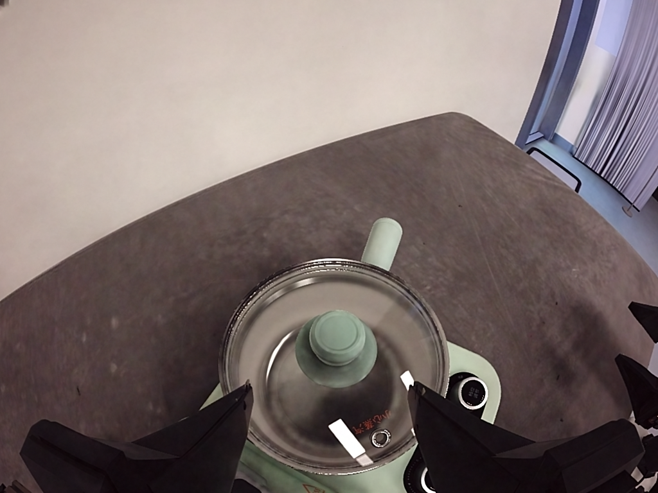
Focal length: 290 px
Find how much deeper point (243, 31) is than the green cooking pot seen at (387, 246) in this image. Give it in centimeters. Reply in plain English.
Answer:
How much farther point (243, 31) is than the green cooking pot seen at (387, 246) from the camera: 7.6 cm.
I'd like to know the distance between point (540, 228) and the green cooking pot seen at (387, 246). Give it in centimeters. Reply in plain English.
Answer:
distance from point (540, 228) to the green cooking pot seen at (387, 246) is roughly 40.0 cm
For this photo, is point (84, 148) or point (626, 251) closer to the camera? Reply in plain English.
Answer:
Of point (84, 148) and point (626, 251), nearest the camera position is point (84, 148).
Out of point (272, 251) and point (265, 190), which is closer in? Reply in plain English.
Answer:
Between point (272, 251) and point (265, 190), the one that comes first in depth is point (272, 251).
